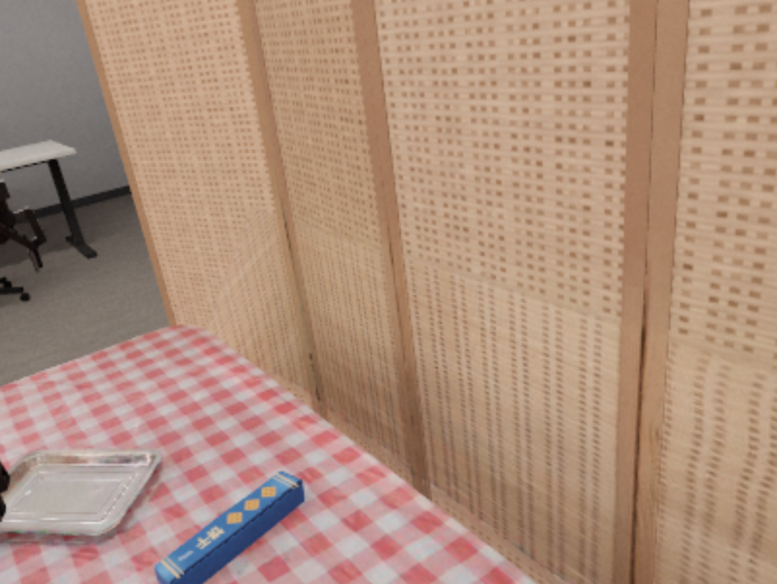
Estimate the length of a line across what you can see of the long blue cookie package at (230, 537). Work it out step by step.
Physical size: about 5.4 cm
Opposite edges: (215, 518), (242, 551)
Size in pixels = sqrt((242 - 215)^2 + (551 - 518)^2) = 43 px
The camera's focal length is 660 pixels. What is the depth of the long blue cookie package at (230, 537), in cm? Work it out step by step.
Depth = focal length * physical size / size in pixels = 660 * 5.4 / 43 = 82.9 cm
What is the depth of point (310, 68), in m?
1.283
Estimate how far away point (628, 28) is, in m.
0.728
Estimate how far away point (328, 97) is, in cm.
125.7
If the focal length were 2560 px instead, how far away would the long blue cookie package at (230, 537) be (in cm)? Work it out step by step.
Depth = focal length * physical size / size in pixels = 2560 * 5.4 / 43 = 321.5 cm
